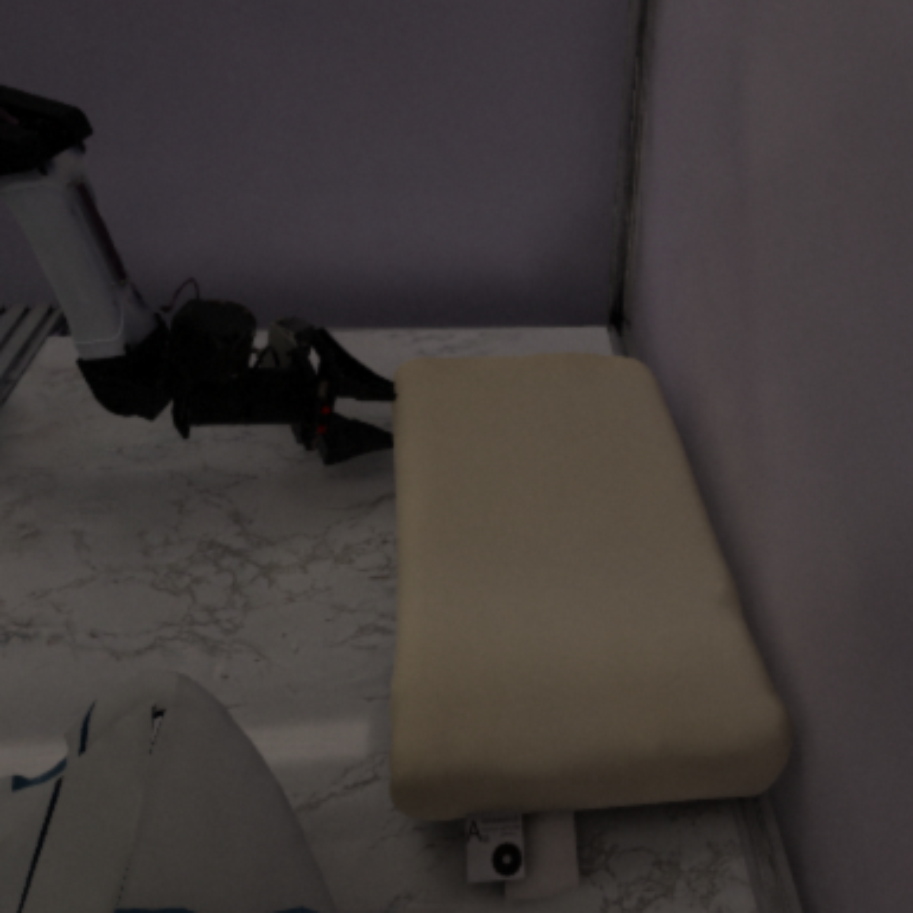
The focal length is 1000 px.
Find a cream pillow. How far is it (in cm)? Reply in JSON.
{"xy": [522, 712], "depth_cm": 69.4}
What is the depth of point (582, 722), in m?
0.692
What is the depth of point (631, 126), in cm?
123.2
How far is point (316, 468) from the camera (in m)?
1.047
